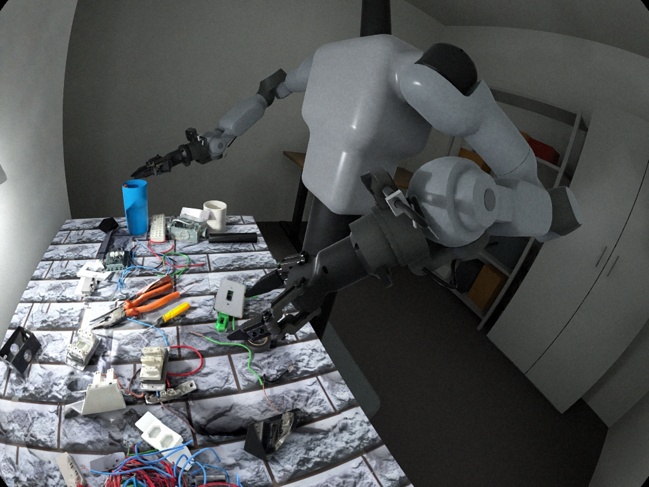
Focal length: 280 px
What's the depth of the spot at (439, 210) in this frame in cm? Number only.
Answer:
23.7
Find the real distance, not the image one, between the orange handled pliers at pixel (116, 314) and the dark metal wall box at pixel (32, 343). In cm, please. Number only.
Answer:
21.7
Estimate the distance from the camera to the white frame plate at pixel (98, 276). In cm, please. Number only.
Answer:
54.1
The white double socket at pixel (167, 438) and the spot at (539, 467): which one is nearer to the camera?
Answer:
white double socket at pixel (167, 438)
